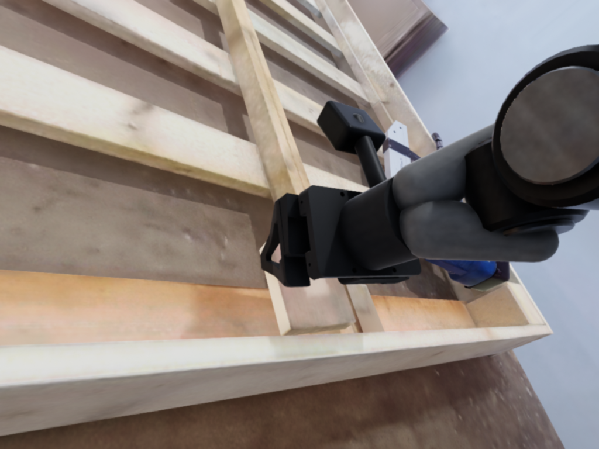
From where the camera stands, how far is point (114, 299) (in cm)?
29.0

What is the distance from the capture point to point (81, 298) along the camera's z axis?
0.901 ft

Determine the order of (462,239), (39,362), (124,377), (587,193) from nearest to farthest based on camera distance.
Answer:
(587,193) < (39,362) < (124,377) < (462,239)

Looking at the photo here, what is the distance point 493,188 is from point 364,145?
10.6 cm

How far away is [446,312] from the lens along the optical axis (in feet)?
2.141

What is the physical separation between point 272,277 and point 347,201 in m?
0.100

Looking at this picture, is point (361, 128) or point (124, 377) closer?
point (124, 377)

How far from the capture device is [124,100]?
1.374 ft

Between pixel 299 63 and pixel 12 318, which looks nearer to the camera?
pixel 12 318

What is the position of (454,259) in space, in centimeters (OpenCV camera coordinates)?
(9.3, 2.1, 23.0)

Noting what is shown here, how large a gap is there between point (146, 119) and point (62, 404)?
310mm

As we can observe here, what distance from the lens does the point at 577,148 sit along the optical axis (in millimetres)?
144

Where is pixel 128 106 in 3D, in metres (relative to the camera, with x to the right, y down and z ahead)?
(-0.186, -0.129, 0.418)

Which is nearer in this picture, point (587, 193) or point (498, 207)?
point (587, 193)

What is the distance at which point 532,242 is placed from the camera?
20.5 centimetres

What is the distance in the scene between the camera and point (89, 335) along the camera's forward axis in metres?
0.265

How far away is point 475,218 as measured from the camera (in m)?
0.216

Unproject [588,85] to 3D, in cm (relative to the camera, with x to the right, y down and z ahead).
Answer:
(10.7, -5.1, 14.1)

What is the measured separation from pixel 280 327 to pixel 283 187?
0.710 ft

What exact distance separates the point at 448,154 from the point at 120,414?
27.6 cm

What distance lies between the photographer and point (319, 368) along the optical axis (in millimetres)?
323

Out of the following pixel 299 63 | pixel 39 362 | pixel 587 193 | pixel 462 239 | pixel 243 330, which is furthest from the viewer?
pixel 299 63

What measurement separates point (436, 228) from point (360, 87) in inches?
38.28
